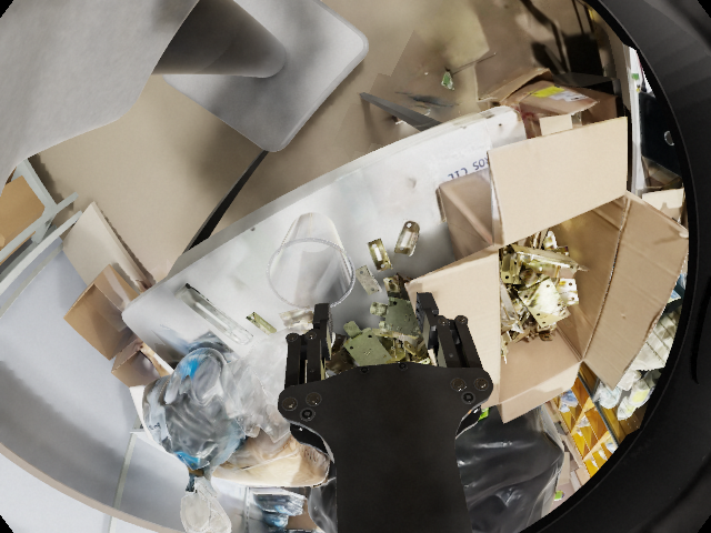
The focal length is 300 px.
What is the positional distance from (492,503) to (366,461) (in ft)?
1.398

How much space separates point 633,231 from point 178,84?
3.526ft

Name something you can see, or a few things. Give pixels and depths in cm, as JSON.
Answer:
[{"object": "clear plastic cup", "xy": [302, 261], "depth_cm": 28.8}]

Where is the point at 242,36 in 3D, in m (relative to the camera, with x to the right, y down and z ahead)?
(-0.156, -0.319, 0.307)

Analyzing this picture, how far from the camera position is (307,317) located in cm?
35.3

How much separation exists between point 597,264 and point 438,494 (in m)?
0.272

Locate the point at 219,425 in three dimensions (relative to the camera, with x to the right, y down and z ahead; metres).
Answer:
(-0.169, 0.198, 0.307)

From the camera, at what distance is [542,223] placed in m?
0.170

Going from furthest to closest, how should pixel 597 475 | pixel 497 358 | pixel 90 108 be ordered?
pixel 497 358 → pixel 90 108 → pixel 597 475

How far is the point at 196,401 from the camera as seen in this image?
29.3 cm

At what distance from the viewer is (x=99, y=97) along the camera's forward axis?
0.384 feet

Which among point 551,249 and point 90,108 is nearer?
point 90,108

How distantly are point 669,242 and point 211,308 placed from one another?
0.458 meters

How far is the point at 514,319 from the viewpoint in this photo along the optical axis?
282mm

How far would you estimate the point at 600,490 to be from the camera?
0.027 ft

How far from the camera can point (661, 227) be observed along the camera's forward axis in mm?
137

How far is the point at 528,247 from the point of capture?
288 millimetres

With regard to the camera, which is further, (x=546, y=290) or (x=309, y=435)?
(x=546, y=290)
